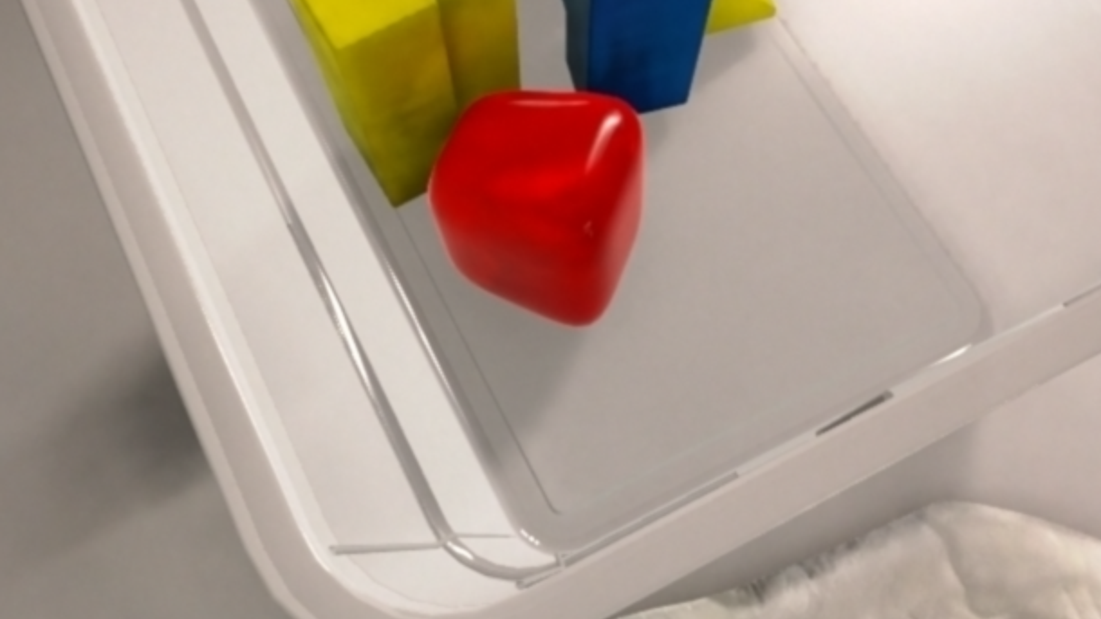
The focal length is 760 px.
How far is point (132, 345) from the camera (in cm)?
21.0
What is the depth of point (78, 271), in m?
0.216
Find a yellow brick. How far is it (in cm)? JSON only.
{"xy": [385, 20], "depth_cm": 15.7}
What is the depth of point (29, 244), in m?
0.218
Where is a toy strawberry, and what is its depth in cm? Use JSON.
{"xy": [560, 215], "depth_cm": 16.0}
